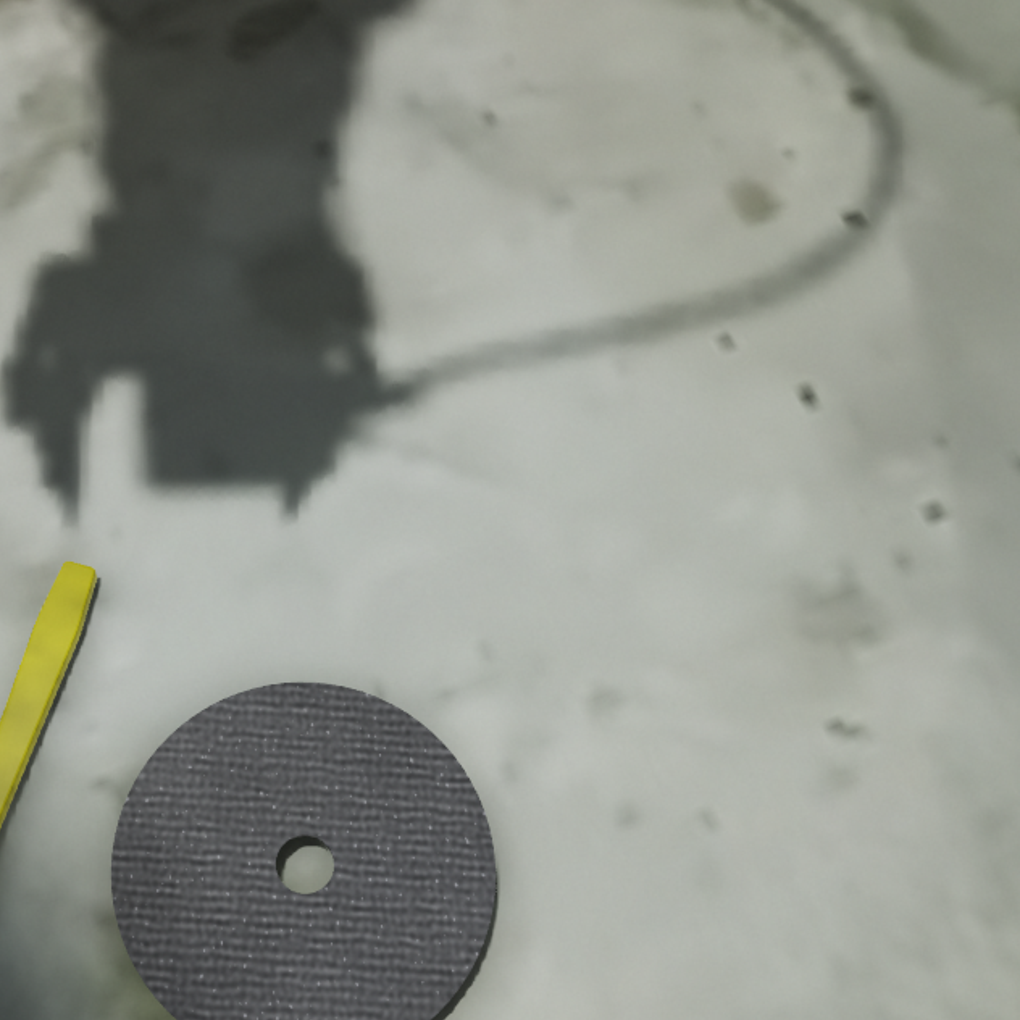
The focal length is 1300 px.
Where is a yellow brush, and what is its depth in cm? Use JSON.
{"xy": [76, 593], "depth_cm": 38.4}
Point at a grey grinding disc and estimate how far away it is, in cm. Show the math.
Location: (268, 743)
Endpoints: (111, 875), (495, 875)
Apparent size = 495 − 111 = 384 px
Real size ≈ 10.4 cm
Depth = focal length × real size / apparent size = 1300 × 10.4 / 384 = 35.2 cm
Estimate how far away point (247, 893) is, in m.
0.35
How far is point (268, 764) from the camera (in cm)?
36.4
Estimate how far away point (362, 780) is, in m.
0.36
